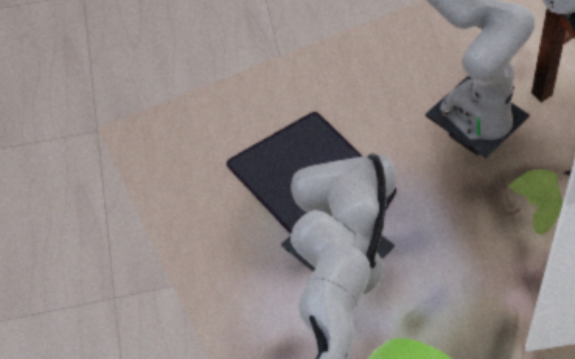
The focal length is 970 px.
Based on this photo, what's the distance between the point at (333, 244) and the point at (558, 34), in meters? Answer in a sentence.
Measured in 3D, the distance from the point at (333, 244) to the point at (558, 34) is 1.18 m.
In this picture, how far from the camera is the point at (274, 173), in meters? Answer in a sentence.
In this image, the depth of the point at (274, 173) is roughly 2.96 m.
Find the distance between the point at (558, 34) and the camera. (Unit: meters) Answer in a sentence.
The photo places the point at (558, 34) at a depth of 2.78 m.
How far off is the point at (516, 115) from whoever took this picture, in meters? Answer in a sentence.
The distance between the lens and the point at (516, 115) is 2.87 m.
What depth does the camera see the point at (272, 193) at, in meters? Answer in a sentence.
The point at (272, 193) sits 2.91 m from the camera.
